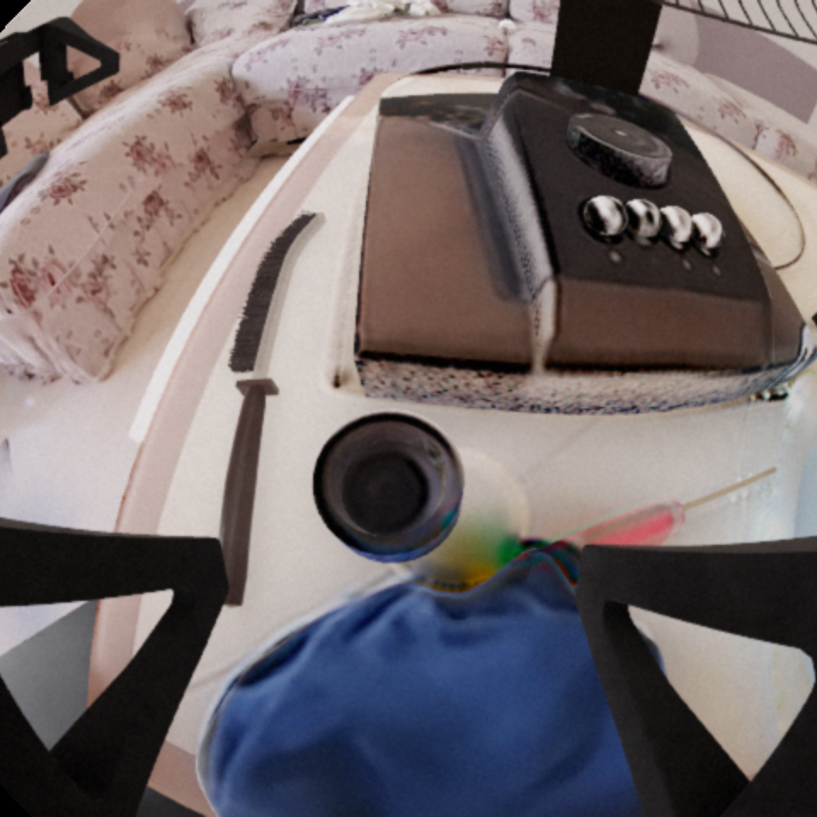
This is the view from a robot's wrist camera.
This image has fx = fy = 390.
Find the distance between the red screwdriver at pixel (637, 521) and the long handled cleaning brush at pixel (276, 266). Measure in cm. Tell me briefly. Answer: roughly 21.5 centimetres
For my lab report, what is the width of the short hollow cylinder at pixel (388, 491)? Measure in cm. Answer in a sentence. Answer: I'd estimate 5.6 centimetres.
